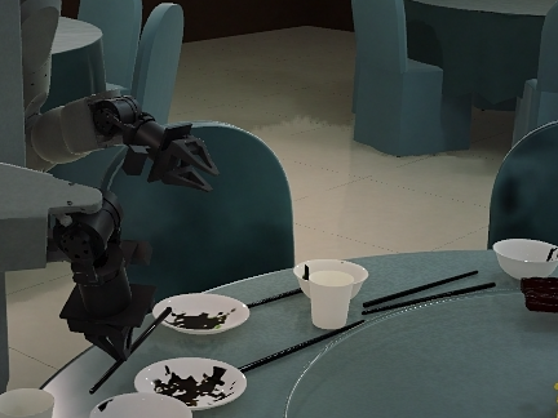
How far does the point at (7, 252) lie from the point of view of this shot? I need it in centimeters. Roughly is fine.
Answer:
119 centimetres
The point at (178, 290) is less than 300 centimetres from camera, true?
Answer:
Yes
Please report the distance between the lens and the point at (34, 137). I need it in centimeters. Roughly is fine.
Answer:
206 centimetres
what is distance of the point at (255, 150) to the camera
I need it in centimeters. Roughly is fine.
Answer:
220 centimetres
Let me check the distance from the point at (7, 252) to the point at (150, 178). I need it in centimeters. Roughly is fine.
Answer:
62 centimetres
i need the depth for the point at (327, 308)
I need it in centimeters. Roughly is fine.
Answer:
160 centimetres
Next: the point at (150, 178) or the point at (35, 164), which is closer to the camera?
Answer:
The point at (150, 178)
